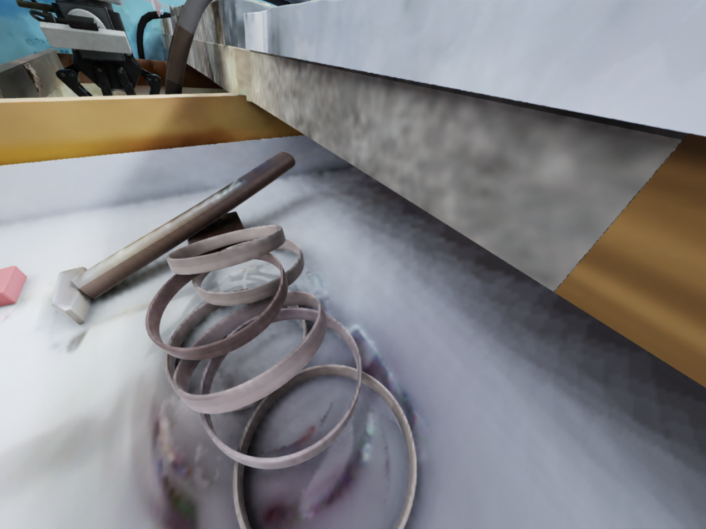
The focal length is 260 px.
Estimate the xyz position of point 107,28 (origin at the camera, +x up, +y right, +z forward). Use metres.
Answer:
(0.333, -0.346, 0.368)

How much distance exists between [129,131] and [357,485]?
0.27 m

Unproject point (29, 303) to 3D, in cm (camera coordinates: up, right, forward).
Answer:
(-2.1, -17.3, 13.9)

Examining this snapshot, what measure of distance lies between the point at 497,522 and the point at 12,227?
0.33m

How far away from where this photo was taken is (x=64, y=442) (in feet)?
0.31

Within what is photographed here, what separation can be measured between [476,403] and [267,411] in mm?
88

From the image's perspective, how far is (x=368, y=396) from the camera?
11.2 centimetres

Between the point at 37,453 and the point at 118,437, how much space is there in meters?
0.03

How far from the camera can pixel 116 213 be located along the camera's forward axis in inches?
8.25

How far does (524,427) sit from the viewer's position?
105mm

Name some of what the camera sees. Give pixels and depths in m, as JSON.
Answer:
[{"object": "hammer", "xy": [69, 283], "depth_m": 0.135}]

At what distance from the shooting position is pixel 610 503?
0.09 m

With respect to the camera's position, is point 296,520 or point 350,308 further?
point 350,308

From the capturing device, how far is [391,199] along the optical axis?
0.830 feet

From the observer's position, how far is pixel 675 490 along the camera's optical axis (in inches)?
3.63

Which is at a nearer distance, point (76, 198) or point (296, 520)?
point (296, 520)

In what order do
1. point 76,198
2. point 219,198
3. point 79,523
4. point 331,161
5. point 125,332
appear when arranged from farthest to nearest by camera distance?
point 331,161
point 76,198
point 219,198
point 125,332
point 79,523

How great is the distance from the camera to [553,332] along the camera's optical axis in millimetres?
142
